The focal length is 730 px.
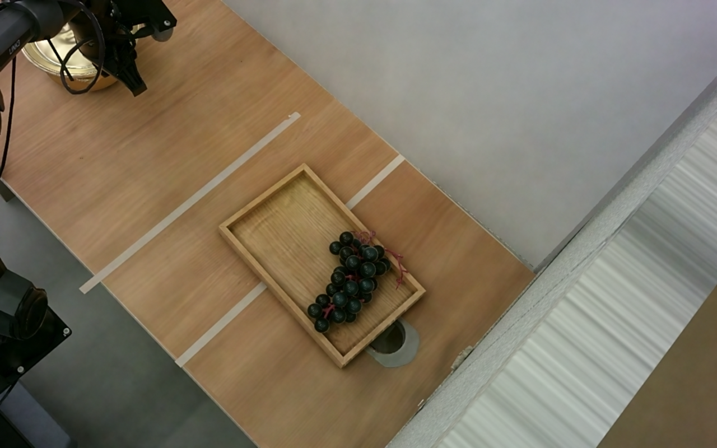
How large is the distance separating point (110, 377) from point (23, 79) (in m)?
0.795

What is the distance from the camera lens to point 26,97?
108.8 centimetres

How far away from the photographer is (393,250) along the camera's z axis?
1061mm

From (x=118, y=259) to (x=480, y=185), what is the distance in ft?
1.675

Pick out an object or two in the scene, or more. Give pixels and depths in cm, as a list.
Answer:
- black grapes (341, 282): 96.6 cm

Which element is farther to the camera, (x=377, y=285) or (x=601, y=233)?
(x=377, y=285)

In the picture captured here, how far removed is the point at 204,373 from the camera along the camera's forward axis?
95.8 centimetres

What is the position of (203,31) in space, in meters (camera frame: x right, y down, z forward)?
(-0.248, -0.308, 1.173)

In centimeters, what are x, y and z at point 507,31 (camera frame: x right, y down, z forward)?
(15.8, -20.4, 77.7)

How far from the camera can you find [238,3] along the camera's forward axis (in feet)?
3.824

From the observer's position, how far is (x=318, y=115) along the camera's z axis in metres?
1.136

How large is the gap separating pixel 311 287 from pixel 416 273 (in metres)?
0.154

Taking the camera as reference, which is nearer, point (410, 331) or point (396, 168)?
point (410, 331)

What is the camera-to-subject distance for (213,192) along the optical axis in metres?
1.063

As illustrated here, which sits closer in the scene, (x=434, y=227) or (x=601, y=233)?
(x=601, y=233)

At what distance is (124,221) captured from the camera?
1.029 m

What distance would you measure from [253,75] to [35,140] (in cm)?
33.5

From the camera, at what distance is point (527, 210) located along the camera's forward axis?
98.4 centimetres
